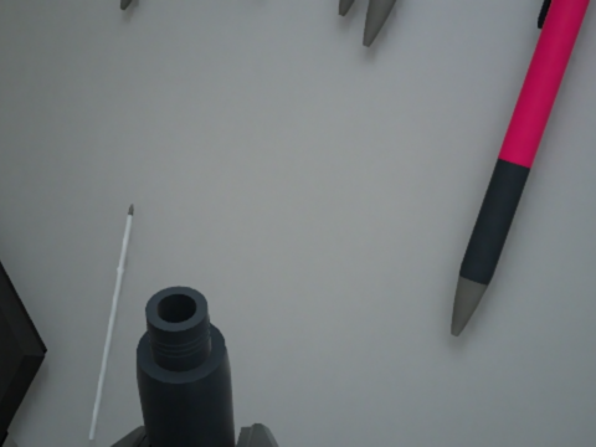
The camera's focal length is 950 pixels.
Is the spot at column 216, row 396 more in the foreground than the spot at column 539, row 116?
Yes.
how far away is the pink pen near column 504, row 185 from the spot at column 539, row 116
About 2.2cm.
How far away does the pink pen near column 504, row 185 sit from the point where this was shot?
About 27.1cm.
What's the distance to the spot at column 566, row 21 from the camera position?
About 26.5cm.
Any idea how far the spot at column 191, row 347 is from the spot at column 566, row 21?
About 20.3cm.
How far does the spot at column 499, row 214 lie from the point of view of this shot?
About 27.1cm.
